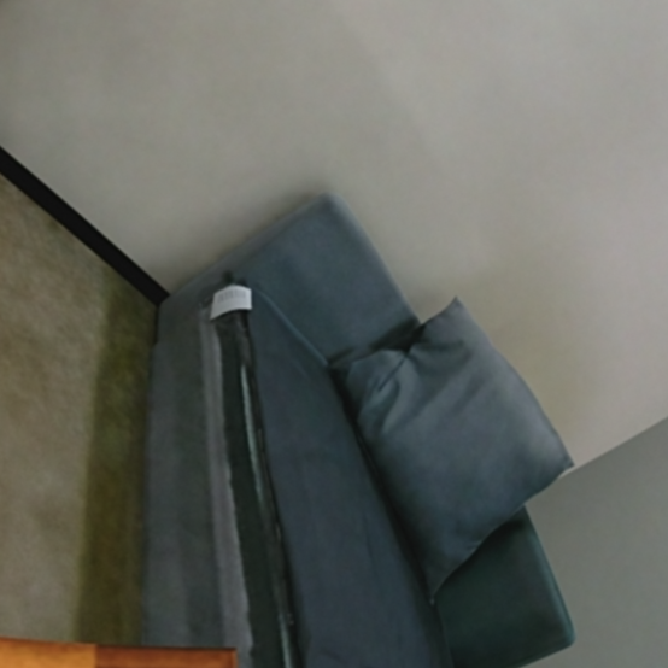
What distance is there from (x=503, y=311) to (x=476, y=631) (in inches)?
40.54

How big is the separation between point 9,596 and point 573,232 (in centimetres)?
175.1

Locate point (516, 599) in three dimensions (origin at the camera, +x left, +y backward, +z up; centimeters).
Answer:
(-45.7, -117.5, -59.8)

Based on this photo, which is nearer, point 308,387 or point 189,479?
point 189,479

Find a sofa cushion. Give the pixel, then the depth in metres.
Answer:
(433, 405), 1.279 metres

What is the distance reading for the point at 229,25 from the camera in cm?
110.6

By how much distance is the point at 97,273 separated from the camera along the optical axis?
4.246 feet

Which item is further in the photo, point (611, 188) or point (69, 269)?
point (611, 188)

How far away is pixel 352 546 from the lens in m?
0.900

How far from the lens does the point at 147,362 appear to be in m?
1.274

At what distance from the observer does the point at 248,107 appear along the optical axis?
1238 millimetres

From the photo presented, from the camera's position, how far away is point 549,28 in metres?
1.248

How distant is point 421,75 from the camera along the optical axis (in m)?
1.279

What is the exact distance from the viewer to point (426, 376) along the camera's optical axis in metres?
1.319

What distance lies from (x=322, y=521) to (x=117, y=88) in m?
1.012

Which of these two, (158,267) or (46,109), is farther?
(158,267)

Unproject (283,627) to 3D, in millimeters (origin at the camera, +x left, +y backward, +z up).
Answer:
(55, -638, -370)

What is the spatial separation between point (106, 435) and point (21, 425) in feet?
0.690
